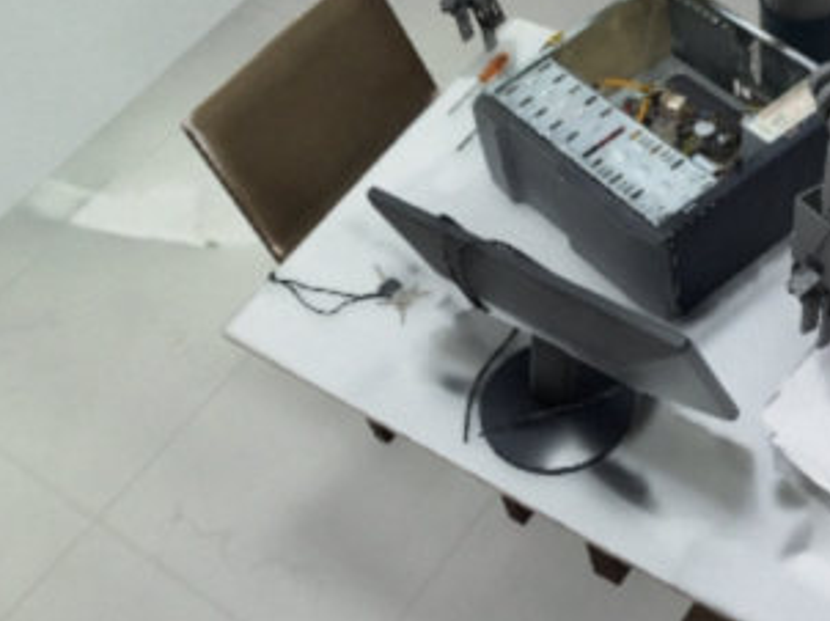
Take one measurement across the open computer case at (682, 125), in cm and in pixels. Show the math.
Real size ≈ 43.1 cm
Endpoints: (554, 225), (786, 46)
Apparent size = √((786 - 554)² + (225 - 46)²) = 293 px
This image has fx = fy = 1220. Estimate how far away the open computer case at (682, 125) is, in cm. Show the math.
Distance = focal length × real size / apparent size = 1220 × 43.1 / 293 = 179.5 cm
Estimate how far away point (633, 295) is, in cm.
175.4
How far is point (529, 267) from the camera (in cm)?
139.7
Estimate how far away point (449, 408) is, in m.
1.729
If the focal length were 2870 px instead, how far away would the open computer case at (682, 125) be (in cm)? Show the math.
Distance = focal length × real size / apparent size = 2870 × 43.1 / 293 = 422.2 cm
